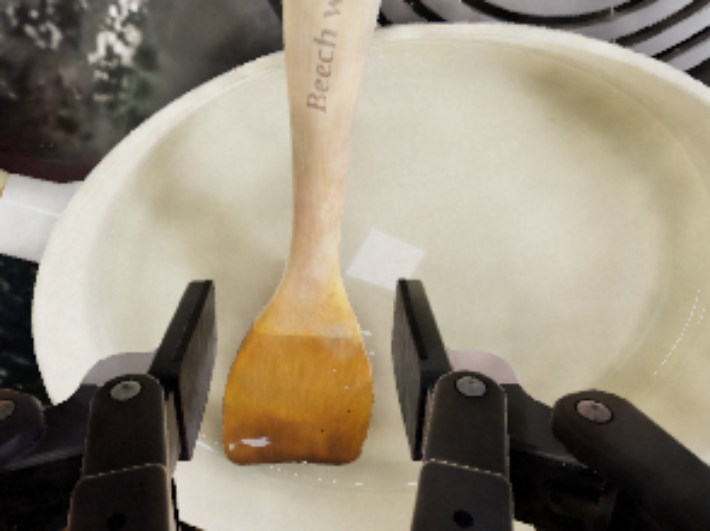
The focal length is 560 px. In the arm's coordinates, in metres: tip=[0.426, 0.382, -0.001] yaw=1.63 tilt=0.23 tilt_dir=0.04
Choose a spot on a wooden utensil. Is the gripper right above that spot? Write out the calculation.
Wooden utensil: pixel (310, 295)
Where the gripper would land: (309, 225)
Gap right in the image ≈ 0.001 m
Gap up in the image ≈ -0.042 m
Image right, in the arm's axes = (cos(yaw), sin(yaw)) = (cos(1.63), sin(1.63)) = (-0.059, 0.998)
Image up, in the arm's axes = (-sin(yaw), cos(yaw)) = (-0.998, -0.059)
Move = gap right · image right + gap up · image up = 0.001 · (-0.059, 0.998) + (-0.042) · (-0.998, -0.059) = (0.042, 0.003) m
Goal = tip + move = (0.426, 0.382) + (0.042, 0.003) = (0.468, 0.385) m
Distance to move = √(0.042² + 0.003²) = 0.042 m
Lined up (within 0.02 m)? 0.042 ≥ 0.02, so no
